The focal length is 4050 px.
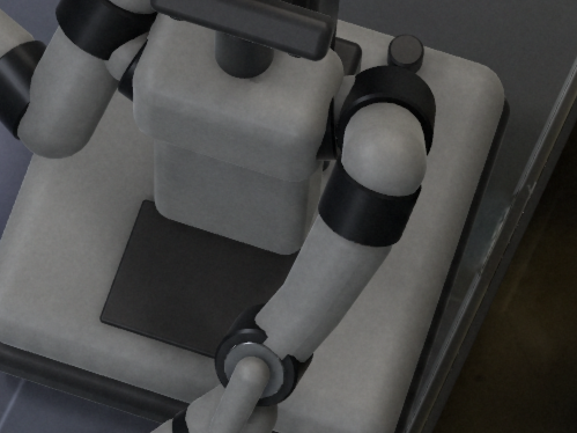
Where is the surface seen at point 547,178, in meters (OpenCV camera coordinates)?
(0.307, -0.044, 4.807)

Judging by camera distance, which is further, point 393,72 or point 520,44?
point 520,44

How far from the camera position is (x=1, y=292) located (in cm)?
438.0

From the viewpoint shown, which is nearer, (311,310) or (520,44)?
(311,310)

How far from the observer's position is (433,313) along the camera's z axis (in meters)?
4.422

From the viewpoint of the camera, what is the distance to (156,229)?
440.2cm

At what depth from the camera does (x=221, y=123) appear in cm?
401.3

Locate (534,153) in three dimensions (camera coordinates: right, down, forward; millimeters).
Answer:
(283, -72, 4666)

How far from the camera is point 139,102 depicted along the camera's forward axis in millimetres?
4040

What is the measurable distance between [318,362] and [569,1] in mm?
630

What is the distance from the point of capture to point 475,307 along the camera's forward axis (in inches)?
180.99

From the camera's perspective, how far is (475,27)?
4.722 m

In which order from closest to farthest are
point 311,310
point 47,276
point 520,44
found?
1. point 311,310
2. point 47,276
3. point 520,44

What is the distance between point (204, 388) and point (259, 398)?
0.292m

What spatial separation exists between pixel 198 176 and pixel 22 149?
0.461m

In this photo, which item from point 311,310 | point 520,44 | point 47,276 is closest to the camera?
point 311,310

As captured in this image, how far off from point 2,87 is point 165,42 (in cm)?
20.2

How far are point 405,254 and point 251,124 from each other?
0.455 metres

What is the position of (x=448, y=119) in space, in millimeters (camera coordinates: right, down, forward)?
(176, -106, 4467)

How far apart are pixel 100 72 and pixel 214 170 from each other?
8.03 inches

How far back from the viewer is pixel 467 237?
452.8cm

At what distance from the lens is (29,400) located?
453.7 centimetres
